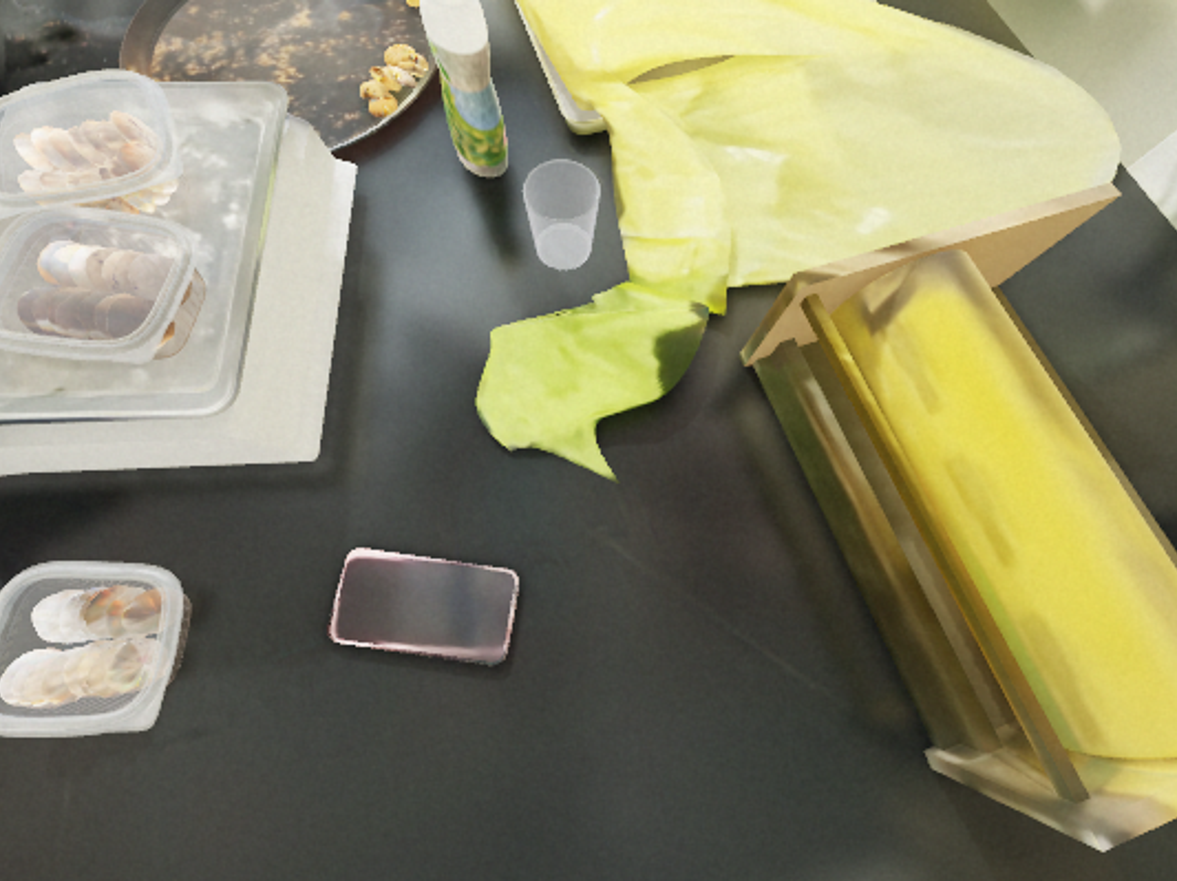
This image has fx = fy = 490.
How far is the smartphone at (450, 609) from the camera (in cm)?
43.4
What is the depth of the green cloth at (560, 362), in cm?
51.2
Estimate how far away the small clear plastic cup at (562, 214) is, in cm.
46.2
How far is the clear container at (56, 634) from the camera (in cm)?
37.0
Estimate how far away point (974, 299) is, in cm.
38.6
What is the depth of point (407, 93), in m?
0.62
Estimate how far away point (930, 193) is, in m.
0.58
